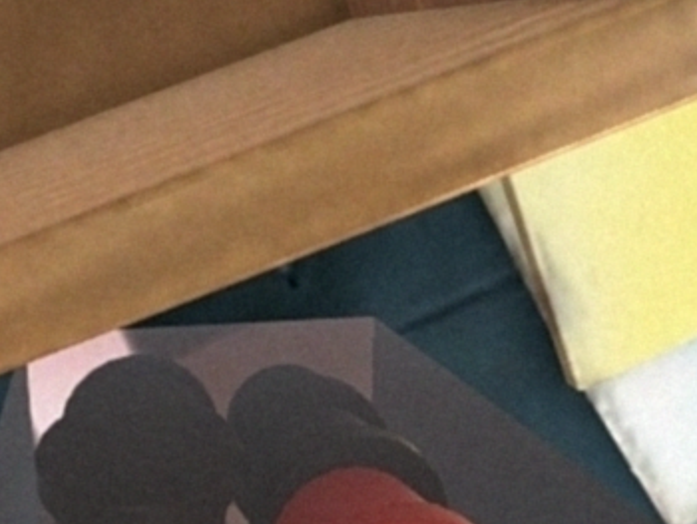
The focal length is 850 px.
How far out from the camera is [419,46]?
102mm

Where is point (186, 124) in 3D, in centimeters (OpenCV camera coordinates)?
(-2.0, -1.7, 10.6)

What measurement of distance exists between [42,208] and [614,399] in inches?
6.79

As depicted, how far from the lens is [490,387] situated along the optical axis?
0.211 meters

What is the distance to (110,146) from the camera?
0.111 meters

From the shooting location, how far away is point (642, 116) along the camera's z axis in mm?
83

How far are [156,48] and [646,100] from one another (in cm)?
11.4

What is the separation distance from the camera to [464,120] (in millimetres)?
78

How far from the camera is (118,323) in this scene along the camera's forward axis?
0.238ft

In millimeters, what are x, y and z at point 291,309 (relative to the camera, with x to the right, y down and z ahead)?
(-13, 11, 193)

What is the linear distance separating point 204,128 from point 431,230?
10.9 centimetres

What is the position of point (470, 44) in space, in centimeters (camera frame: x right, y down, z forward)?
(1.2, -2.2, 9.0)

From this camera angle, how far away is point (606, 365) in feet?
0.688

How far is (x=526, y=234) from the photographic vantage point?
7.82 inches

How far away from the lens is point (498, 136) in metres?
0.079
